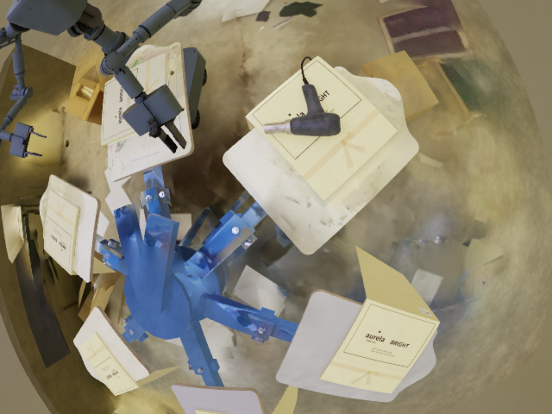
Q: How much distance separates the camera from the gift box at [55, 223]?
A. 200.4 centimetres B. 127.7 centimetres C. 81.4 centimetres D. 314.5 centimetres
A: C. 81.4 centimetres
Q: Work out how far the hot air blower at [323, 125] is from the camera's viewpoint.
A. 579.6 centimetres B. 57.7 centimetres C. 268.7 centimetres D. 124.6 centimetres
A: B. 57.7 centimetres
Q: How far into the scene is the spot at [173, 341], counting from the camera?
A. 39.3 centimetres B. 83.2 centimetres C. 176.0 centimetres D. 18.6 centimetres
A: C. 176.0 centimetres
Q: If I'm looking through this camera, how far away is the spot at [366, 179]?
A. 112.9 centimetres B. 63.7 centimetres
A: B. 63.7 centimetres
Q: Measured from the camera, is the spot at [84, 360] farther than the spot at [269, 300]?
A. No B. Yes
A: A. No
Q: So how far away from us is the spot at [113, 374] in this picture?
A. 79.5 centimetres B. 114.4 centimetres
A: A. 79.5 centimetres
